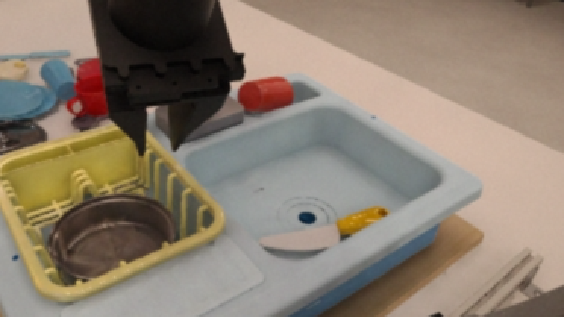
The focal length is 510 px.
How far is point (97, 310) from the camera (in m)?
0.323
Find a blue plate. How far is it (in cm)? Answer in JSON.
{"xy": [2, 99], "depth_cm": 70.7}
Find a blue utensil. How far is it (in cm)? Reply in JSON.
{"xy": [58, 53], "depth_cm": 85.0}
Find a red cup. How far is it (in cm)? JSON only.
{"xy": [255, 93], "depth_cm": 53.0}
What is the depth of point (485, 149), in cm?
70.3
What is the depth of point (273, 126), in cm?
54.4
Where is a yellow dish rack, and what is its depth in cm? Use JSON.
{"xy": [49, 176], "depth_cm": 44.9}
